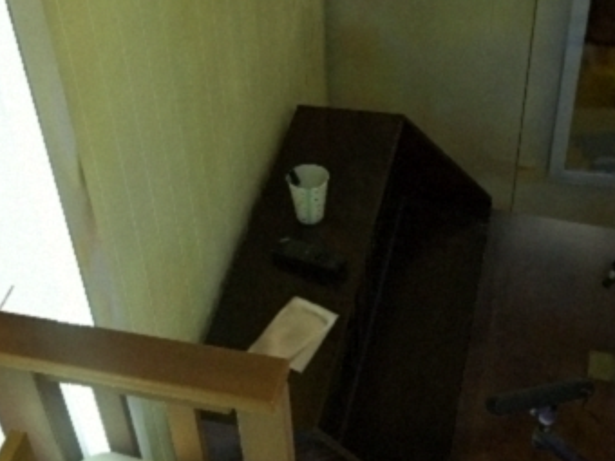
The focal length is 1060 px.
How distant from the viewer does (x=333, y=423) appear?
226.7 centimetres

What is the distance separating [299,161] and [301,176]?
0.180 meters

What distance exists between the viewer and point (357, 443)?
2233 mm

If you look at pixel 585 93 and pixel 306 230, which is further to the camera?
pixel 585 93

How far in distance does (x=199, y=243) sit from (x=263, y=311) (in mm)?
203

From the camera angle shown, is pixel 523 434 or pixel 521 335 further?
pixel 521 335

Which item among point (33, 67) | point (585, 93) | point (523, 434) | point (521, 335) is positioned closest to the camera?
point (33, 67)

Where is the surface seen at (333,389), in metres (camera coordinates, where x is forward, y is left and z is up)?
(2.172, -0.054, -0.328)

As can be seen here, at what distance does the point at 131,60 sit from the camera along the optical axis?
64.48 inches

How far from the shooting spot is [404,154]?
2724mm

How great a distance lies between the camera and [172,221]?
1.924 metres

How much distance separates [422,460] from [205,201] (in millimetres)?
699

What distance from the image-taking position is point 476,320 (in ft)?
8.151

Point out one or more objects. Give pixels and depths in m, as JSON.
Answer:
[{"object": "cream folded sheet", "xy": [290, 337], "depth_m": 2.111}, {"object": "black remote control", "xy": [295, 257], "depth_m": 2.259}, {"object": "white spotted cup", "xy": [313, 197], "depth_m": 2.319}]

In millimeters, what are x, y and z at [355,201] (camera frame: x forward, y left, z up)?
(2427, -108, 65)

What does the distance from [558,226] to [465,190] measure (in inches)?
9.67

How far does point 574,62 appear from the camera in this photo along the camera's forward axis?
2.922m

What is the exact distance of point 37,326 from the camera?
1.118 meters
